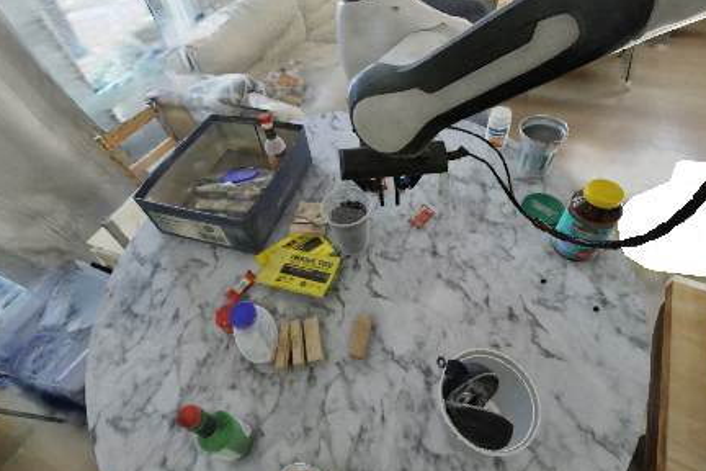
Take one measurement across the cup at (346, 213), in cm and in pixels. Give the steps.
True size ≈ 13.6 cm
Opposite edges: (346, 186), (346, 253)
Size in pixels = 253 - 186 = 67 px
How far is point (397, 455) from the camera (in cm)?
53.0
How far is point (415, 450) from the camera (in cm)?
53.2
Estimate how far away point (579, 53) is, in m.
0.239
